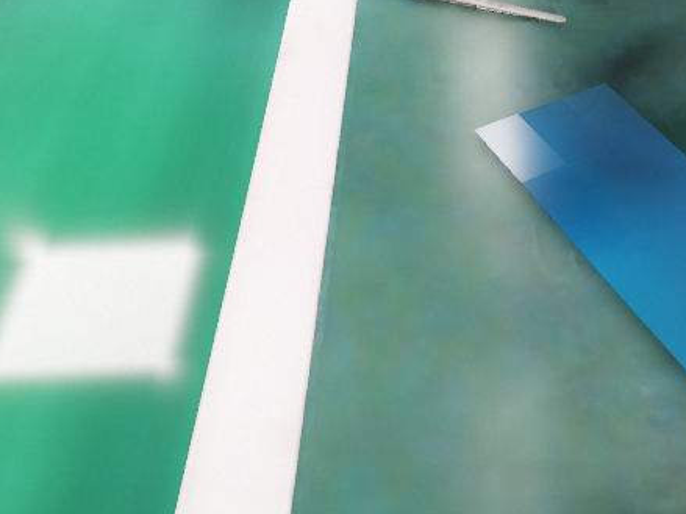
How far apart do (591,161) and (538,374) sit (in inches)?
5.21

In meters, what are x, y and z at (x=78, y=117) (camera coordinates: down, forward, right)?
(-0.069, 0.461, -0.135)

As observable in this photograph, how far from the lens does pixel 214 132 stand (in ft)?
1.424

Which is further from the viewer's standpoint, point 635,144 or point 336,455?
point 635,144

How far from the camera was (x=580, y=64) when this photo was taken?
423 millimetres

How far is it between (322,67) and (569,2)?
16.2cm

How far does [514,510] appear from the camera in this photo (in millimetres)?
244

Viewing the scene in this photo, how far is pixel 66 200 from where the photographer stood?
413mm

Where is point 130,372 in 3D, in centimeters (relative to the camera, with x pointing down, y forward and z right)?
(5.1, 32.8, -8.5)

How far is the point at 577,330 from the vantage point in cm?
29.4

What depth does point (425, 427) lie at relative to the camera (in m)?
0.276

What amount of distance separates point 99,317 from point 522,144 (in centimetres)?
21.7

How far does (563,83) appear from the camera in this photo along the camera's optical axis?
16.26 inches

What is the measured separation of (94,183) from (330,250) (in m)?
0.136

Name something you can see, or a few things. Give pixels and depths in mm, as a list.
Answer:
- white conveyor rail (285, 235): 362 mm

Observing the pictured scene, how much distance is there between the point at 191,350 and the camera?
0.330 meters
